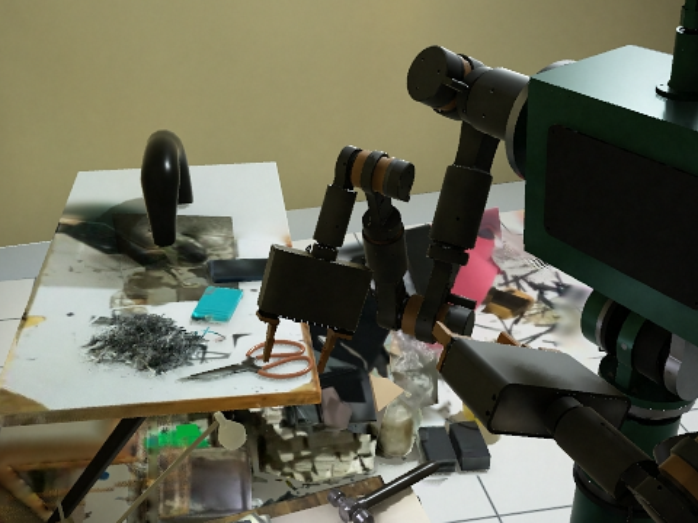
### How far away does the teal card holder at (214, 302) sit from the point where this was shot?
150.3cm

### Depth of the grey ball peen hammer at (346, 506) from the viewer?
118.9cm

### Where along the depth axis is the spot at (681, 105), counting from the camera?
90.6cm

### The spot at (557, 205) is how far from the camera?
104.9cm

### Is the gap between the camera and the orange handled scissors at (249, 362) smaller than 100cm?
No

### the spot at (452, 218) vs the spot at (343, 175), which is further away
The spot at (452, 218)

### How far is the spot at (466, 378) from where the picture was taken?
74.2cm

### Quick check: how far is the grey ball peen hammer at (346, 506) from the orange handled scissors at (249, 362)?
28.9cm

